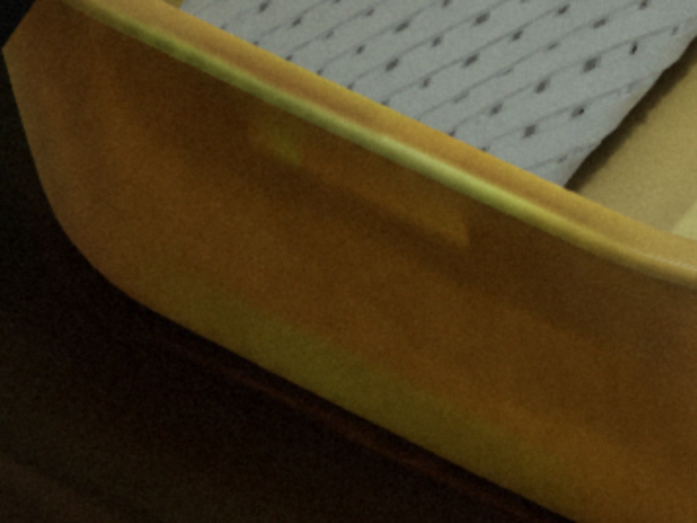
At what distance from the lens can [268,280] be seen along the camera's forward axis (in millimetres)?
558

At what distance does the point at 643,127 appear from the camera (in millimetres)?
614

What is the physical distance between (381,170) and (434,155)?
0.01 metres

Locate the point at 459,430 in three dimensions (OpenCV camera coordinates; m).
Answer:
(0.013, 0.020, 0.559)

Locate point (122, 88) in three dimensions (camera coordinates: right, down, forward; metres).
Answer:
(-0.026, -0.020, 0.547)

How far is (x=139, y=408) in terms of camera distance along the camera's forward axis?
581 millimetres

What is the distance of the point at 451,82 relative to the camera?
603mm

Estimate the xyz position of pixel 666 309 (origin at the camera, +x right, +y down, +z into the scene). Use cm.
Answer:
(3.5, 0.5, 51.6)

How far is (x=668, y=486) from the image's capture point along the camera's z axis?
542 millimetres

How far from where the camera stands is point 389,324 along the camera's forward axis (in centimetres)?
54.9

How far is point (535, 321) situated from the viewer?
53.1 centimetres

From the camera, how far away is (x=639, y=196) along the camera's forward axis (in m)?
0.60

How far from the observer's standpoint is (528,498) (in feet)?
1.85
